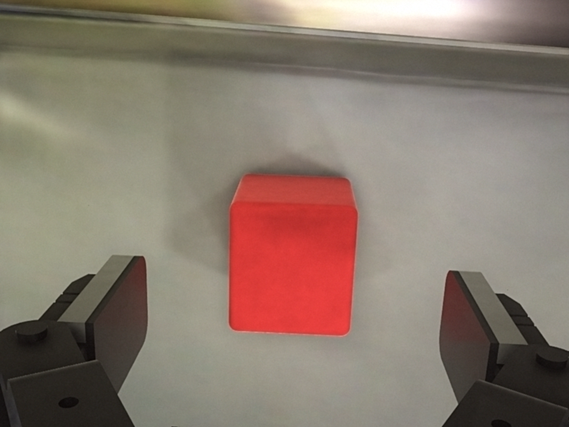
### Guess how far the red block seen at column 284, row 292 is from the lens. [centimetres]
Roughly 18.9cm from the viewpoint.

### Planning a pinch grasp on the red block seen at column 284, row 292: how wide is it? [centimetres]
About 3.6cm, judging by the image.

